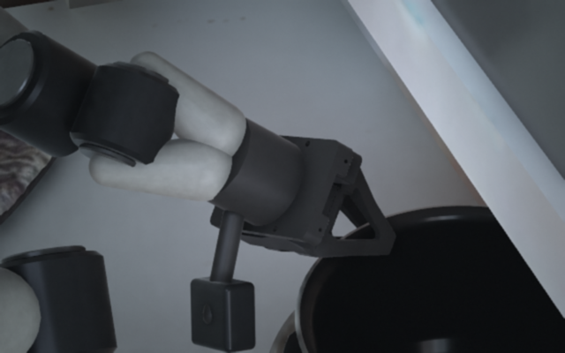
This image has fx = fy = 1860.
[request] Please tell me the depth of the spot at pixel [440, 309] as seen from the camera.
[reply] The spot at pixel [440, 309] lies at roughly 126 cm from the camera.
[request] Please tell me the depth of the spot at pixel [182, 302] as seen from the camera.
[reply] The spot at pixel [182, 302] lies at roughly 155 cm from the camera.
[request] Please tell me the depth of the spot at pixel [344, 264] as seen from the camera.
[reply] The spot at pixel [344, 264] lies at roughly 120 cm from the camera.
